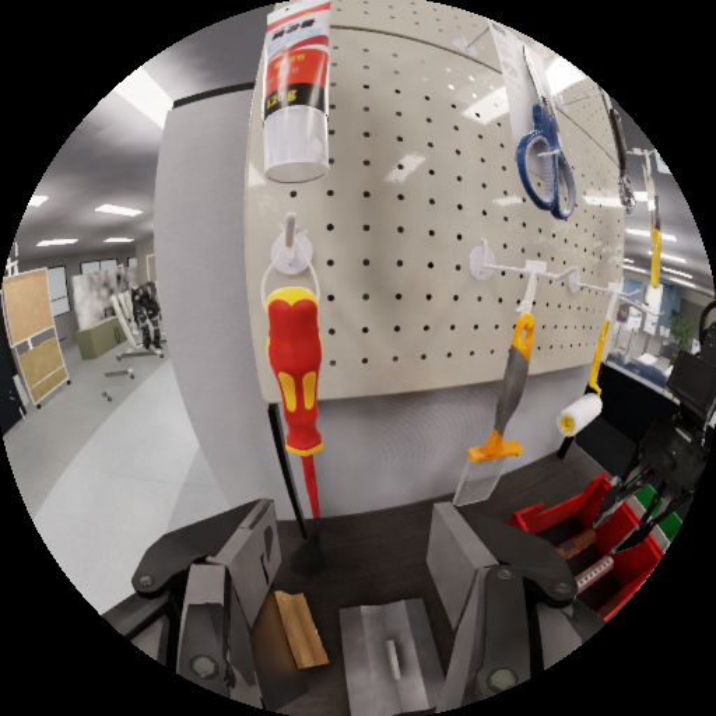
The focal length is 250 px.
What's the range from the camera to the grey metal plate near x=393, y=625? 0.181 m
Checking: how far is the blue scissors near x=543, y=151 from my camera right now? 0.100 m
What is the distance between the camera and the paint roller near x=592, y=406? 0.227 m
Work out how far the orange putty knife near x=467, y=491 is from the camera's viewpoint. 0.230 m
